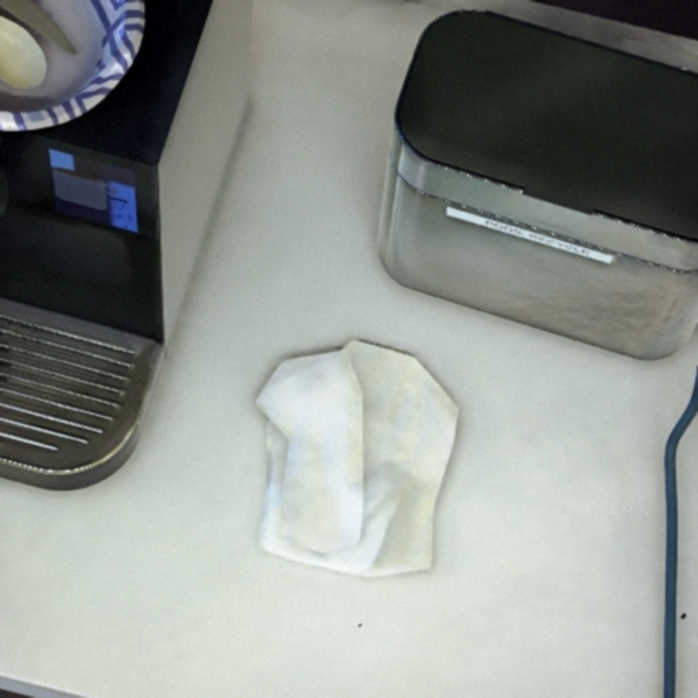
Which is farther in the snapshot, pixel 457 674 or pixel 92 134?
pixel 457 674

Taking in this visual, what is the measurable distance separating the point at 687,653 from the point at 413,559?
0.204 m

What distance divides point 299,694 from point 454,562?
147mm

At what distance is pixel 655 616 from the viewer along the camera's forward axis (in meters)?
1.832

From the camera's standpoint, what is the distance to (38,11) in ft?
5.273

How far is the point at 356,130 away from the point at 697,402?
1.138ft

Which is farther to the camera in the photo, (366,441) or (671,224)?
(366,441)

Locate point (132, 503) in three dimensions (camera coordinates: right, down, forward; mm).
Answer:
(-154, 110, 1843)

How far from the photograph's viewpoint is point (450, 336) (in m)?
1.904

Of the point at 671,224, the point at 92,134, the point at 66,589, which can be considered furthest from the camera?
the point at 66,589

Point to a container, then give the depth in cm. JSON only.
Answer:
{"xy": [600, 181], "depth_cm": 171.6}

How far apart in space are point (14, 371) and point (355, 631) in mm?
303

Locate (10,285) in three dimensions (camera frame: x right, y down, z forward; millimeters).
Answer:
(-239, -45, 1827)

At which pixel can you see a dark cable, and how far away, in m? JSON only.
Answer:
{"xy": [668, 665], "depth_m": 1.790}

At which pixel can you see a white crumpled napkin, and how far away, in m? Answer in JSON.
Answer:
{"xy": [333, 464], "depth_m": 1.844}

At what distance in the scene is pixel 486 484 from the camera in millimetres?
1862

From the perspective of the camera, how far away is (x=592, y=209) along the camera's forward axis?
1.708m

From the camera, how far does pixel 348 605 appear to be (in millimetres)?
1823

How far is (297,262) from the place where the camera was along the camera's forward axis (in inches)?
75.56

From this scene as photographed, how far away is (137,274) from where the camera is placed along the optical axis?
1.746m
